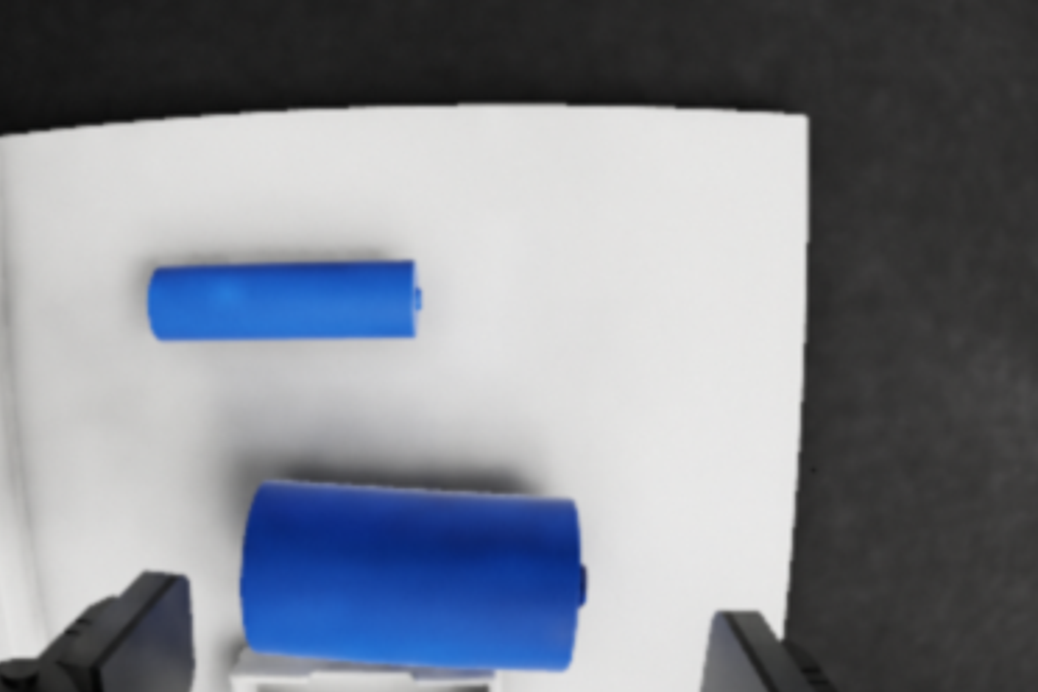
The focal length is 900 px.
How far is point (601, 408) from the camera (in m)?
0.18
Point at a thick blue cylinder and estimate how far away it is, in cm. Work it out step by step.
Pixel: (302, 601)
Endpoints: (240, 566), (588, 587)
Span in the image = √((588 - 240)² + (587 - 566)²) = 349 px
Actual span ≈ 5.9 cm
Depth = focal length · actual span / span in the image = 900 · 5.9 / 349 = 15.2 cm
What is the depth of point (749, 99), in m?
0.17
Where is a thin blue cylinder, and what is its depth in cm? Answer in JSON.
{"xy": [269, 288], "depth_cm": 15.5}
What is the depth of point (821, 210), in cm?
17.7
